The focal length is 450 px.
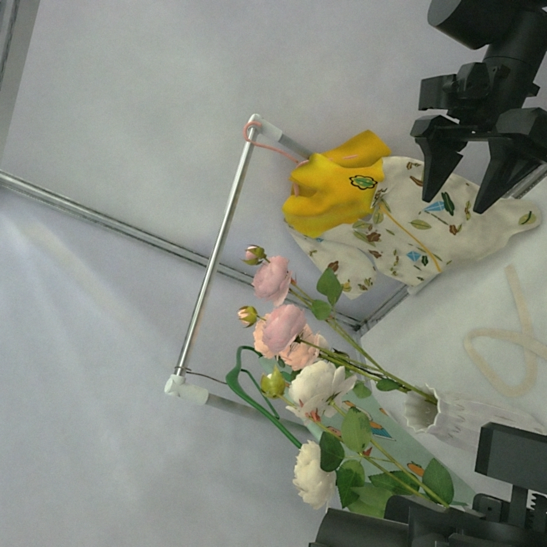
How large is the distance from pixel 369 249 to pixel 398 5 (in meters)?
0.468

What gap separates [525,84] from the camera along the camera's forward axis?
463 mm

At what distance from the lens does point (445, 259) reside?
91.8 cm

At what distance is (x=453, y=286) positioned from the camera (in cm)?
99.1

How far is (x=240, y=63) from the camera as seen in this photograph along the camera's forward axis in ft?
2.654

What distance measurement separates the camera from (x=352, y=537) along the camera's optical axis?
257mm

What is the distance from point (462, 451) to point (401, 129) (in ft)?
2.063

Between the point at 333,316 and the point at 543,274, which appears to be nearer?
the point at 543,274

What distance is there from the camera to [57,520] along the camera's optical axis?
2.026 ft

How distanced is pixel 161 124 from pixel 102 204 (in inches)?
9.45

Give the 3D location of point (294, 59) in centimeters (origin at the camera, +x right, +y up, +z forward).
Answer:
(3.8, 38.5, 80.9)

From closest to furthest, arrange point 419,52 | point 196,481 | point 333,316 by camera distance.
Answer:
point 196,481 → point 419,52 → point 333,316

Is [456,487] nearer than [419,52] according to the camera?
Yes

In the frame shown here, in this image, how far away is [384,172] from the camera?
31.58 inches

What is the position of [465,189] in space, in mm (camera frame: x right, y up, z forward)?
(366, 161, 860)

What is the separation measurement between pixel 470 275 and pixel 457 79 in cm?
61.0

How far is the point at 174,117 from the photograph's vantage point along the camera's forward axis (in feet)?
2.855
